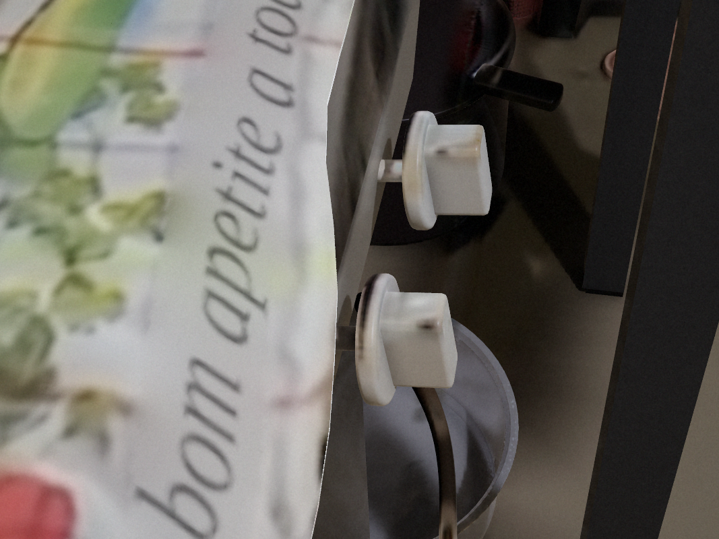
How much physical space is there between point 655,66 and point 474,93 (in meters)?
0.214

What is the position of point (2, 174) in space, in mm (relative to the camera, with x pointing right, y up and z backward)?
(-75, 20, -276)

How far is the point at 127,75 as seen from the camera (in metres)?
0.296

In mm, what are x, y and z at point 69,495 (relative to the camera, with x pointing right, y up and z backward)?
(-50, -39, -226)

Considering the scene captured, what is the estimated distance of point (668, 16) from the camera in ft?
3.511

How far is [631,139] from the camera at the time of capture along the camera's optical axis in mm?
1178

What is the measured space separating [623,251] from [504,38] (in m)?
0.244

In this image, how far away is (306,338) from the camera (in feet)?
0.886

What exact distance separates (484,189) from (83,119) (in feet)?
0.508

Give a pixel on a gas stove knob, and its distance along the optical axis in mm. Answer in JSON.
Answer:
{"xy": [399, 327], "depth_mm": 354}

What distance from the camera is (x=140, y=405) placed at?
24.1 centimetres

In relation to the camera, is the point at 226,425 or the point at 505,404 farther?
the point at 505,404

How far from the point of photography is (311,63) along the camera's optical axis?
30.7cm

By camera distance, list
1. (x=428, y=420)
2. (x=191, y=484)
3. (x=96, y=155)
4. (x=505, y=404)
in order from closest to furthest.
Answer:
(x=191, y=484), (x=96, y=155), (x=428, y=420), (x=505, y=404)

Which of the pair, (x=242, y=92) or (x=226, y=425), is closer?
(x=226, y=425)

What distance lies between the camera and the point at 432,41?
130.3cm

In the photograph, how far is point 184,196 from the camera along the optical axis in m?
0.271

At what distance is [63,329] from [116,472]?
0.032 metres
